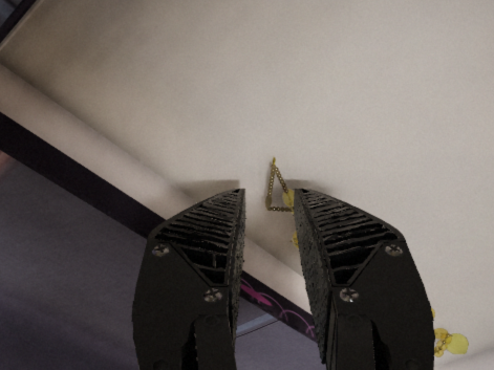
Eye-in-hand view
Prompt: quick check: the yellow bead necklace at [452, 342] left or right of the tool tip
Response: Right, that's it.

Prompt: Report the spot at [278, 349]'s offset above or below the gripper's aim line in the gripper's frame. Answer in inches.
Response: In the gripper's own frame, the vertical correction needed to align with the spot at [278, 349] is 5.4 inches down.

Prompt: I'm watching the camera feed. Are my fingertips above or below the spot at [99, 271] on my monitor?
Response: In the frame, the fingertips are above the spot at [99, 271].

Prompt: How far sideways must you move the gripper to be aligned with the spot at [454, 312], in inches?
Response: It comes to 4.1 inches to the right.

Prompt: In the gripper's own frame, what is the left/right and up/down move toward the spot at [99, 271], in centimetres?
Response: You'd move 8.3 centimetres to the left and 6.2 centimetres down.

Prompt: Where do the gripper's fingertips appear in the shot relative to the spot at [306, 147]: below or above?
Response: The gripper's fingertips appear below the spot at [306, 147] in the shot.

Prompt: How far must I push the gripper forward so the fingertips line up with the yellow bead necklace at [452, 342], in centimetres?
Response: 3.8 centimetres or so.

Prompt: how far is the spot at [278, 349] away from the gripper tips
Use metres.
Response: 0.149 metres away.

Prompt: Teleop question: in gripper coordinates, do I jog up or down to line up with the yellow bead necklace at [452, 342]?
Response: The gripper should go down.

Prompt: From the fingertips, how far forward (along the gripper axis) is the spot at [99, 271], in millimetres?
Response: Approximately 33 millimetres.

